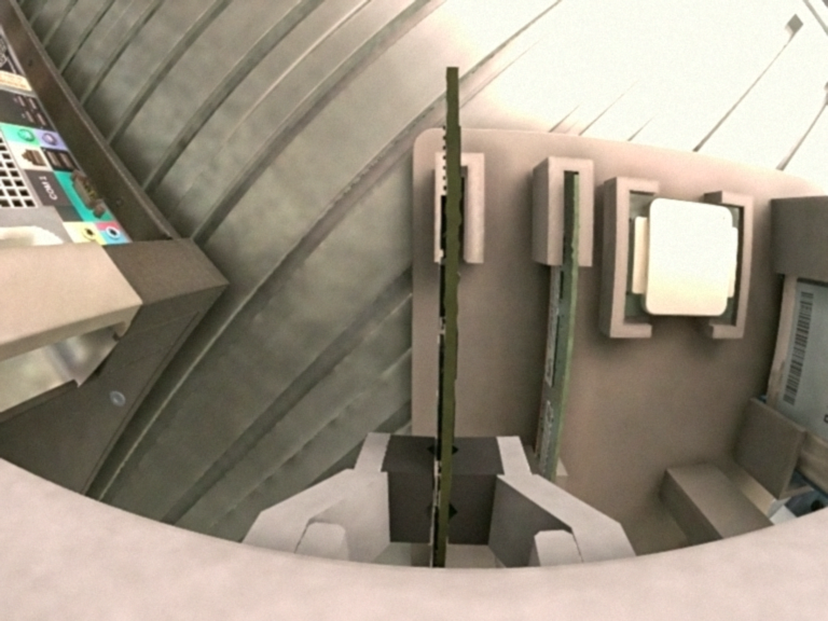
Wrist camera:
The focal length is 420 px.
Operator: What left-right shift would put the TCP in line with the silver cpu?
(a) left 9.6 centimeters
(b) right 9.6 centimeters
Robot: b
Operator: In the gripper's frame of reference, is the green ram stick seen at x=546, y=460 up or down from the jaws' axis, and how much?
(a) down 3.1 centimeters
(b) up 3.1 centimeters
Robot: a
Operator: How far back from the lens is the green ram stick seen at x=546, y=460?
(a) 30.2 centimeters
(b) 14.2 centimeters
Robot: b
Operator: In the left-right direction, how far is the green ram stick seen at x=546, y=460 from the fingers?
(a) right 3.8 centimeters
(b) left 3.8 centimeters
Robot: a
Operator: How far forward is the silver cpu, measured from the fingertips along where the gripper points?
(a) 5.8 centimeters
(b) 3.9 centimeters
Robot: a
